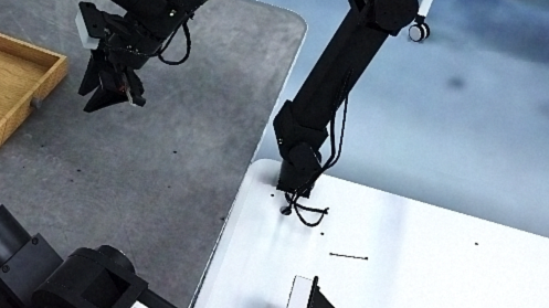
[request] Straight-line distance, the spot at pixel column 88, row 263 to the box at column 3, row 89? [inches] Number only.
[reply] 33
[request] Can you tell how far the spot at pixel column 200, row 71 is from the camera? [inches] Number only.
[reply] 54
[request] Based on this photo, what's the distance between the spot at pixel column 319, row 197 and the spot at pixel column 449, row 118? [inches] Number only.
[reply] 61
